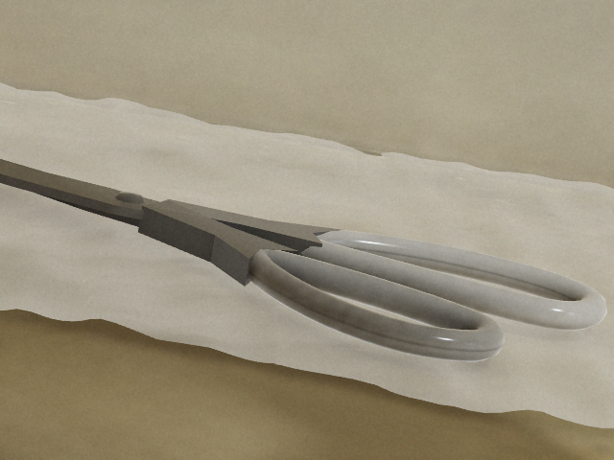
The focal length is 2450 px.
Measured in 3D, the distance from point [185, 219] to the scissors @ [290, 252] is 0.030 metres.
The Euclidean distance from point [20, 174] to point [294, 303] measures 0.101 metres.
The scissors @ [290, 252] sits 0.597 metres from the camera.
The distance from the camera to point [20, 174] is 0.632 metres.
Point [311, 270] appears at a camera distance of 0.589 metres.
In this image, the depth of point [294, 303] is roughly 0.566 metres.
